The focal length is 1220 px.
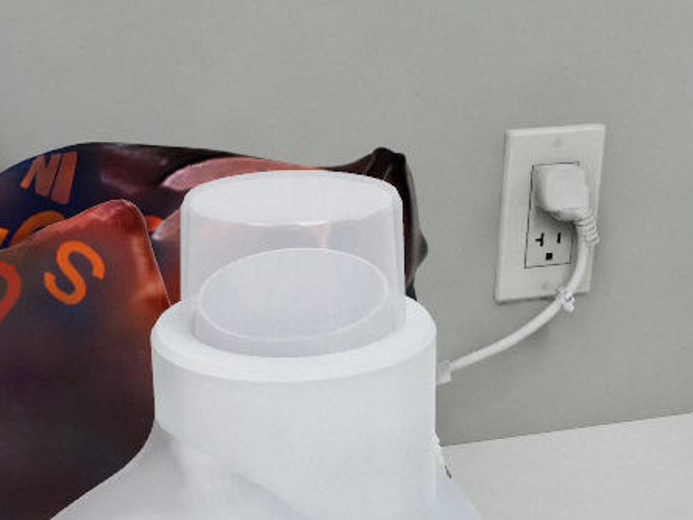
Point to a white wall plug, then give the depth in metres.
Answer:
(553, 186), 0.782 metres

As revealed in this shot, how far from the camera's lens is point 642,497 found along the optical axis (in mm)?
771

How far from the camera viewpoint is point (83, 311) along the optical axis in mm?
413

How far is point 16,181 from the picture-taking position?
1.719ft

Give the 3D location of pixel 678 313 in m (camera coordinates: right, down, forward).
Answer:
(0.233, 0.038, 0.874)

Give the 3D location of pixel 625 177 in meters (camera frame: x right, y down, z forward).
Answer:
(0.185, -0.055, 0.828)

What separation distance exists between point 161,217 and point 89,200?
4.0cm

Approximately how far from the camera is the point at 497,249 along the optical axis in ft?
2.655

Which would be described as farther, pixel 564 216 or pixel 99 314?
pixel 564 216

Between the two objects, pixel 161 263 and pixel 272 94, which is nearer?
pixel 161 263

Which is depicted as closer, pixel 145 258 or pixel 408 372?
pixel 408 372

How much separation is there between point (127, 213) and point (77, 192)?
0.142 m

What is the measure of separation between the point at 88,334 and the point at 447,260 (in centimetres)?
41.4

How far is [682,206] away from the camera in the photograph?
85.0cm

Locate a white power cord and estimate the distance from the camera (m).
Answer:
[540, 319], 0.790 m

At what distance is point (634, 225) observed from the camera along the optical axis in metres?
0.841

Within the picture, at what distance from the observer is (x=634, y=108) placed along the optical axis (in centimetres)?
81.6

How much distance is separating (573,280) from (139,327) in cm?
44.2

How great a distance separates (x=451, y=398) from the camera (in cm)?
83.1
